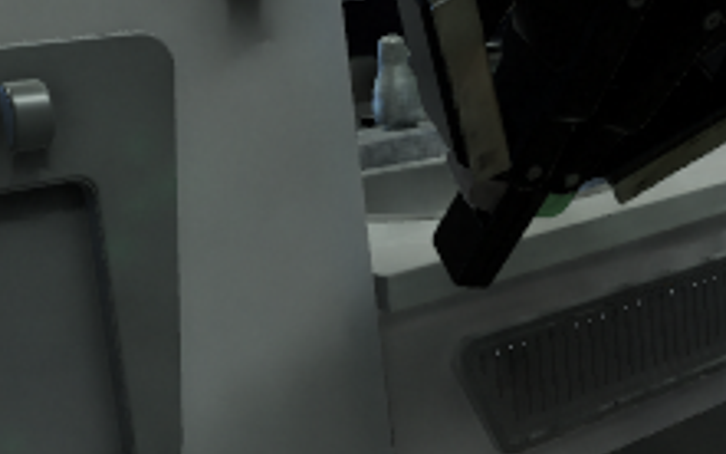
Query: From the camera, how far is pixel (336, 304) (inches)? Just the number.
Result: 14.4
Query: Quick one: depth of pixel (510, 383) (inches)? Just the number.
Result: 15.9
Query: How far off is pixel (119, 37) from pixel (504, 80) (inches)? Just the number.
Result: 4.0
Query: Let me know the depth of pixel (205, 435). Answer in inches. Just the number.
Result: 13.6
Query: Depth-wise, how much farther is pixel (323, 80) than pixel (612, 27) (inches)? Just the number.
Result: 3.0
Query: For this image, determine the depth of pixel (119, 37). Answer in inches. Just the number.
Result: 12.6
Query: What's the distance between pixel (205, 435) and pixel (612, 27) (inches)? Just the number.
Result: 6.4
